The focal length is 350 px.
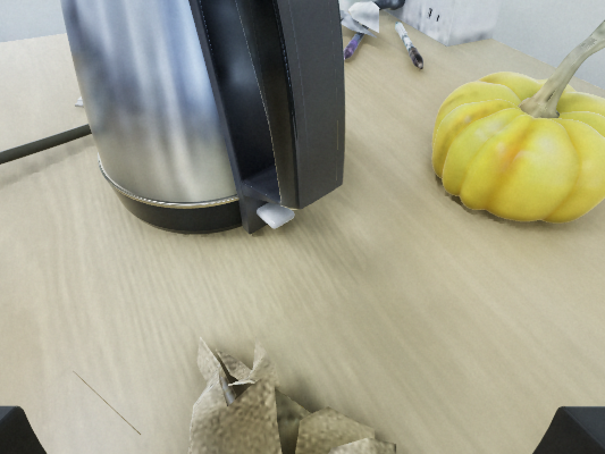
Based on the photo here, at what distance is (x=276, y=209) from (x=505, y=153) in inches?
5.63

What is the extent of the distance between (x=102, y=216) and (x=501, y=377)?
0.863 ft

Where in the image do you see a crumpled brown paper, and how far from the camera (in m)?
(216, 428), 0.127 m

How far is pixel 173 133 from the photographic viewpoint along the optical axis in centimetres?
18.2

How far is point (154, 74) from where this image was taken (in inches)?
6.47

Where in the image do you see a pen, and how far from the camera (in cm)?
[402, 33], 46.5 cm

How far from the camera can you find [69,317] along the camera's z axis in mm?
195

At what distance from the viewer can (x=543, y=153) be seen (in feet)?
0.69

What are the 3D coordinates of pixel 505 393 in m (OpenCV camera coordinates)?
(0.100, 0.082, 0.176)

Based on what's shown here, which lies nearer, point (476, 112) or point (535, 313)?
point (535, 313)

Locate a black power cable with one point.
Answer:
(65, 135)

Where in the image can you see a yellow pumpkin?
(484, 133)

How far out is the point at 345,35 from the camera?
47.7 centimetres

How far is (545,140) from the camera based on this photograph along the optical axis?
0.21 metres

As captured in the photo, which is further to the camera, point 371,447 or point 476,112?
point 476,112

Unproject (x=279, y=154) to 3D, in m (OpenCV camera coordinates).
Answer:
(-0.010, -0.031, 0.154)

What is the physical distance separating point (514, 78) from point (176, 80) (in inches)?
9.17

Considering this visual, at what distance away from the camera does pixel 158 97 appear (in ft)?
0.56

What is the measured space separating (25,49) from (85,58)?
1.210 feet

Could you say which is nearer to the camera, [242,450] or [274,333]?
[242,450]

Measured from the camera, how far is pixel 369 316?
201 mm
